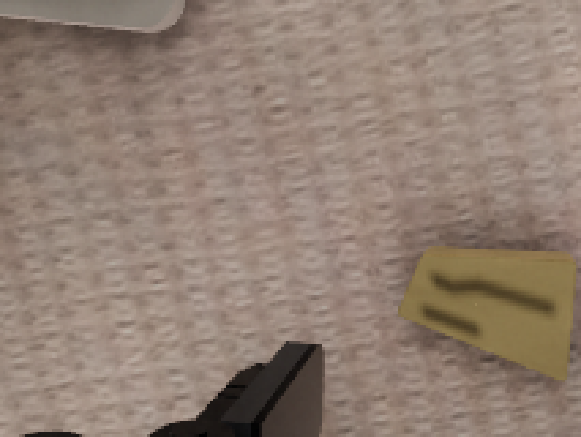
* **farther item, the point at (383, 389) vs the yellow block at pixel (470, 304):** The point at (383, 389).
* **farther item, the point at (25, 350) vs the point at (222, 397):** The point at (25, 350).
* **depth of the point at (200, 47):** 21.8 centimeters.
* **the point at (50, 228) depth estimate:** 23.7 centimeters.
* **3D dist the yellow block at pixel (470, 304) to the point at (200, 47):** 10.4 centimeters.
